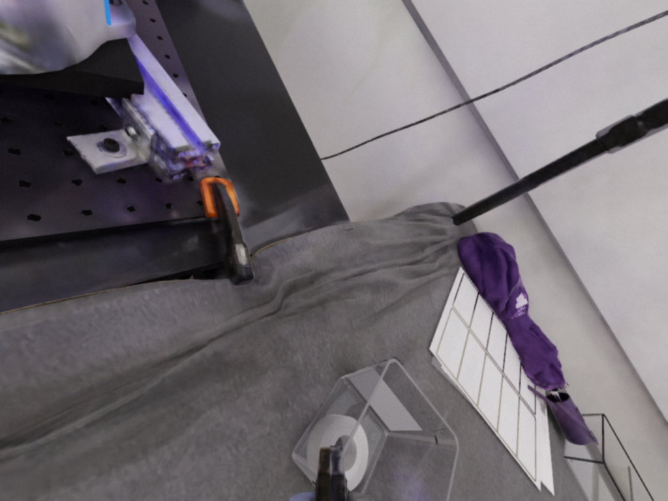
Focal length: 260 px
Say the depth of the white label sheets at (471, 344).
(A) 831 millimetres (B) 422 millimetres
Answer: (B) 422 millimetres
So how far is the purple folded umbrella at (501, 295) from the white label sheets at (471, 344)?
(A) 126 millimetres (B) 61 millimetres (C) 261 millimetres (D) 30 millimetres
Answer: (A) 126 millimetres
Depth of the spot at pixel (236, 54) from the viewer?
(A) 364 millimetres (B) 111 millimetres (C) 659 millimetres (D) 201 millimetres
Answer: (A) 364 millimetres
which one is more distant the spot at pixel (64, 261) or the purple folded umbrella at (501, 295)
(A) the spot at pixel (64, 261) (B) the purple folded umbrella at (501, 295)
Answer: (B) the purple folded umbrella at (501, 295)
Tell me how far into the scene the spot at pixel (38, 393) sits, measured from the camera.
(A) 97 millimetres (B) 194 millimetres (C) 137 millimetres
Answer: (C) 137 millimetres
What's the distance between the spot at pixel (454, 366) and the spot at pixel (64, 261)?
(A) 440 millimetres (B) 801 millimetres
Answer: (A) 440 millimetres
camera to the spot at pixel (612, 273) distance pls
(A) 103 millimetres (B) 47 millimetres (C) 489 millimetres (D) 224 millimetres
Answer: (C) 489 millimetres
